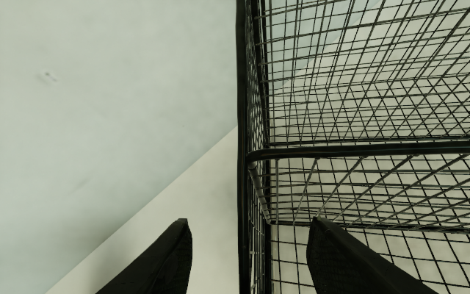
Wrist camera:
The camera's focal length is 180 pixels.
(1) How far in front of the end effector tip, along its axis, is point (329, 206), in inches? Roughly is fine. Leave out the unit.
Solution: 4
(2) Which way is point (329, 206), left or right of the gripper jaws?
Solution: right
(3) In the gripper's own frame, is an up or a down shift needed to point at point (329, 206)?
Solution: down
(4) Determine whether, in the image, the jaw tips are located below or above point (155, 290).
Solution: above
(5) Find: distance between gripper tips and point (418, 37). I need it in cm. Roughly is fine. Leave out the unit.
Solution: 43
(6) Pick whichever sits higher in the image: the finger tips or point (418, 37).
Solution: point (418, 37)
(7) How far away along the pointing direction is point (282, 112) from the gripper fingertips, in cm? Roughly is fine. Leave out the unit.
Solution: 21
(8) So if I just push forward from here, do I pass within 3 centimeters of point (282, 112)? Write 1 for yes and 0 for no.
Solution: 0
